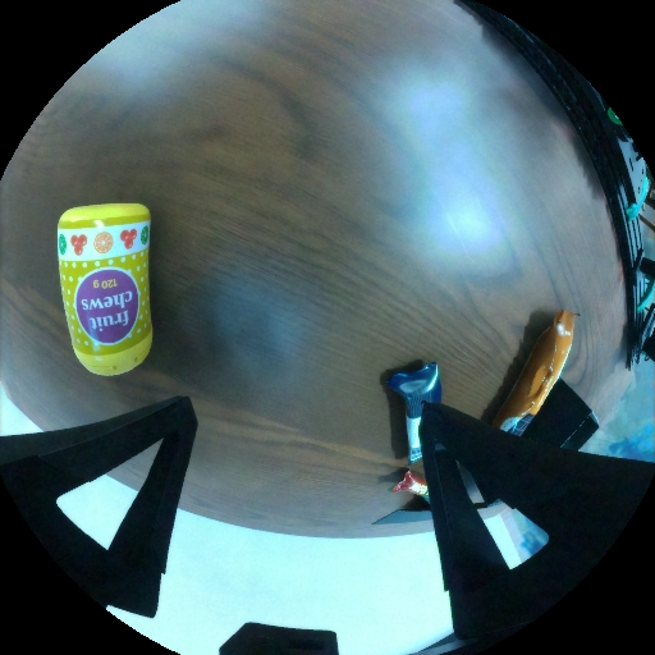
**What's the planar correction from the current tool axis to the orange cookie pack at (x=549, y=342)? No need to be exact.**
right: 21 cm and down: 1 cm

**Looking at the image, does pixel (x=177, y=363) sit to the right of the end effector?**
no

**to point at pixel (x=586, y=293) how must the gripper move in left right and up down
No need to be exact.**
right: 31 cm and up: 4 cm

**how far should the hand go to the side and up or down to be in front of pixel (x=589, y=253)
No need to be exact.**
right: 29 cm and up: 8 cm

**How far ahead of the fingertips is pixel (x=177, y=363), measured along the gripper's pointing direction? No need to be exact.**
8 cm

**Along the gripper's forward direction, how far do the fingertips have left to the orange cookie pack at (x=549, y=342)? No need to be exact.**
8 cm

